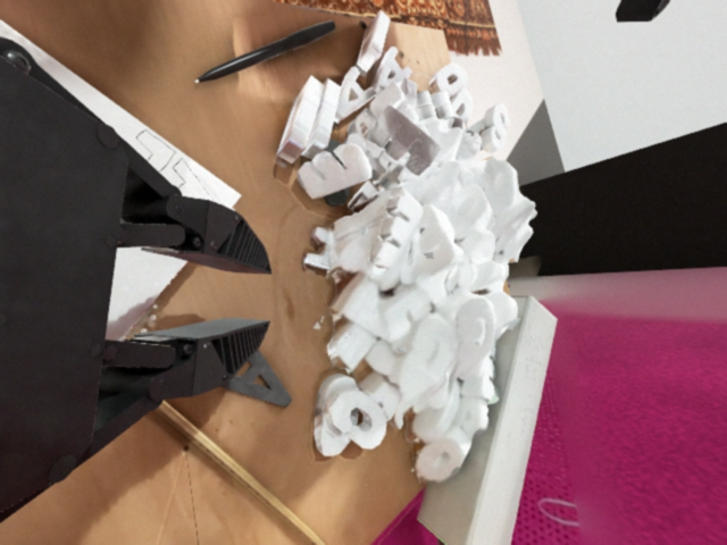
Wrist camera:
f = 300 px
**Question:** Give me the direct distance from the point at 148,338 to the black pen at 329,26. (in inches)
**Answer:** 12.5

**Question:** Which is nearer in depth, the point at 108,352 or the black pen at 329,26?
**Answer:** point at 108,352

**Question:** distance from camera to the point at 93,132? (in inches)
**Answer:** 2.6

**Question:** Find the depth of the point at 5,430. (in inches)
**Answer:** 2.1

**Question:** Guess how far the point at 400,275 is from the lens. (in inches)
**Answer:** 10.5

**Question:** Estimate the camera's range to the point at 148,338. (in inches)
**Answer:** 4.4

